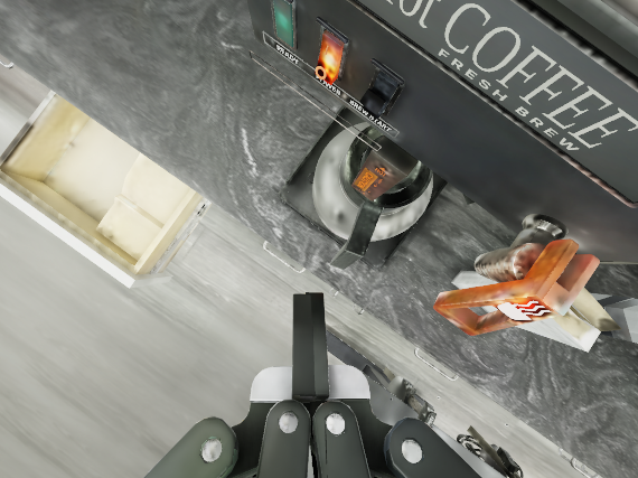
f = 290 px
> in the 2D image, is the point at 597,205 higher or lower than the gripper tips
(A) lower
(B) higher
B
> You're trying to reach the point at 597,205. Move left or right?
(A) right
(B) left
A
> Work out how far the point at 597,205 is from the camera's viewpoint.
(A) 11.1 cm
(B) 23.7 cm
A
